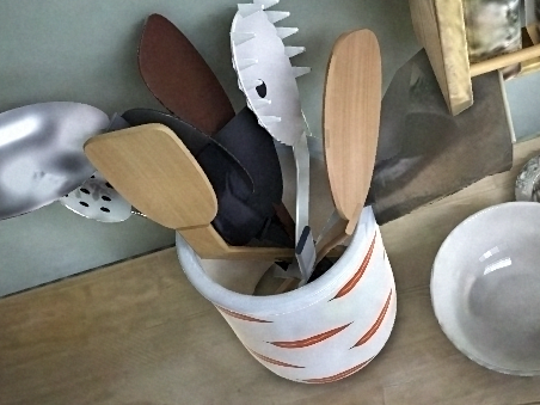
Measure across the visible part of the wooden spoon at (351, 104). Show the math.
True size ≈ 13.5 cm
Edges: (343, 239), (356, 28)
Size in the image = √((356 - 343)² + (239 - 28)²) = 211 px
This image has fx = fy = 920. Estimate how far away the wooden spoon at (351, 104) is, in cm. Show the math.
Depth = focal length × true size / size in the image = 920 × 13.5 / 211 = 58.9 cm
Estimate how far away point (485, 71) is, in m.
0.591
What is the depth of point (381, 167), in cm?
63.4
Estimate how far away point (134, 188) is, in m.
0.579
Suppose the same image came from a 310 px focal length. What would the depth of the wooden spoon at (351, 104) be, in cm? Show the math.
Depth = focal length × true size / size in the image = 310 × 13.5 / 211 = 19.8 cm
